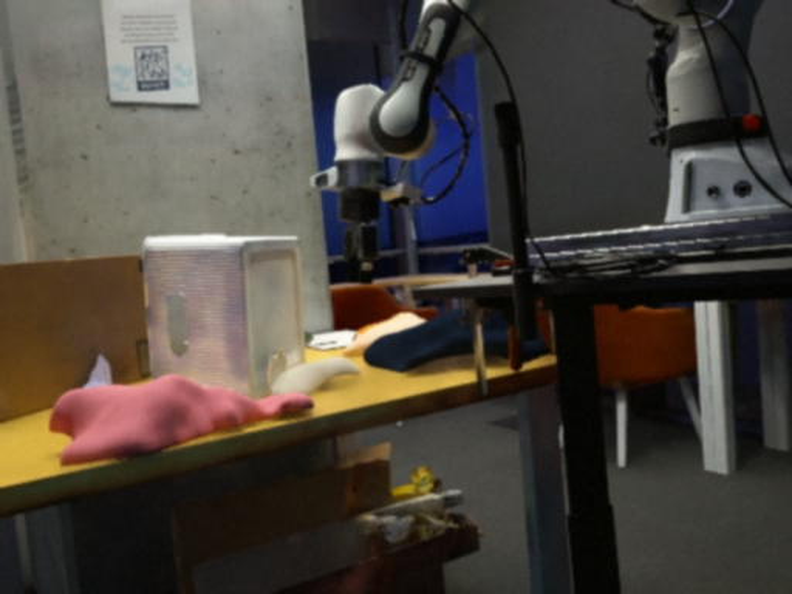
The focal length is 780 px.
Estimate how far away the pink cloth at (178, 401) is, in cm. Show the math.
True span ≈ 9.5 cm
Edge pixels: (174, 374), (186, 442)
Span in pixels = √((186 - 174)² + (442 - 374)²) = 69 px
Depth = focal length · true span / span in pixels = 780 · 9.5 / 69 = 107.4 cm
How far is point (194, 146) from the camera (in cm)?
197.3
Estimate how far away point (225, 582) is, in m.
1.719
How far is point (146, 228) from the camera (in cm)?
191.1
